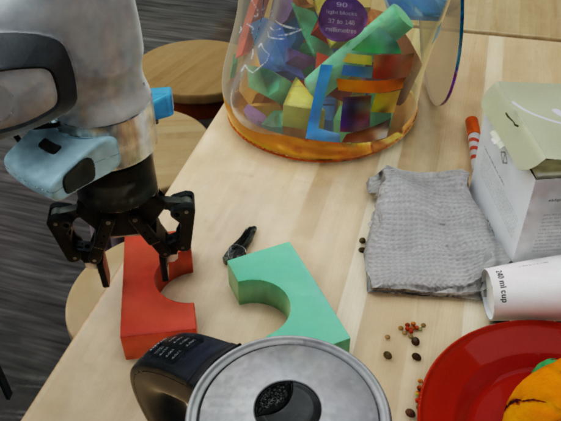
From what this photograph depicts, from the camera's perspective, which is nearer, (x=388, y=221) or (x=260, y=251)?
(x=260, y=251)

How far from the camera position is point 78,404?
65.0 centimetres

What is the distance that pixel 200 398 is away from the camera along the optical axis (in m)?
0.400

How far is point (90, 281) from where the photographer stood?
1.209 meters

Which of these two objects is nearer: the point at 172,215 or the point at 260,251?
the point at 172,215

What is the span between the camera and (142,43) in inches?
21.46

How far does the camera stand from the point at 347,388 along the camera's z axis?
1.303 ft

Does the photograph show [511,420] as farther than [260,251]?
No

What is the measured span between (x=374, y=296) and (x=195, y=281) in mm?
201

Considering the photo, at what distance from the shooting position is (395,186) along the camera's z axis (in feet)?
2.724

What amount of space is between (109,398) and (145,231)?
16.5cm

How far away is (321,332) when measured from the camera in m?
0.666

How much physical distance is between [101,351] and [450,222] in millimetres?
423

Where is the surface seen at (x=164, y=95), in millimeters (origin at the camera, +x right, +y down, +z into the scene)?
(-112, -111, 660)

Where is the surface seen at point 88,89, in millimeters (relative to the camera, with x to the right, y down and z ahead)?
(-147, -93, 524)

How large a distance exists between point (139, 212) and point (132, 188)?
0.052 meters

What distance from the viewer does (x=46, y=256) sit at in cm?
218.7
